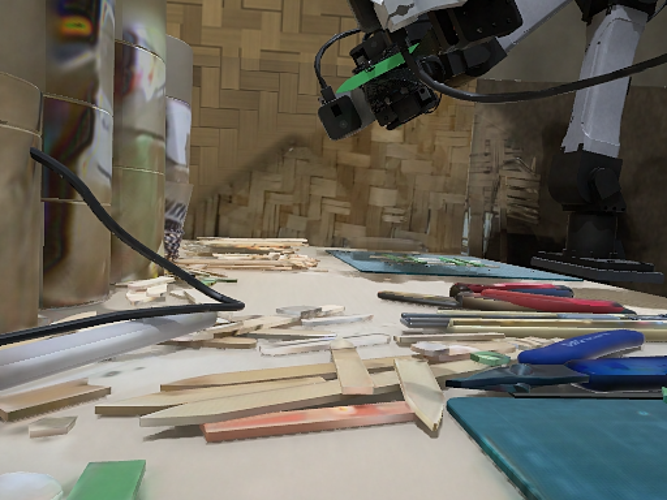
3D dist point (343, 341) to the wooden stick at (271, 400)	65 mm
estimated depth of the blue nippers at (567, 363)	161 mm
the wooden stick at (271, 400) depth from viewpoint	124 mm
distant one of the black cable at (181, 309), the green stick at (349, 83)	The green stick
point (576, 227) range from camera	724 mm
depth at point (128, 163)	324 mm
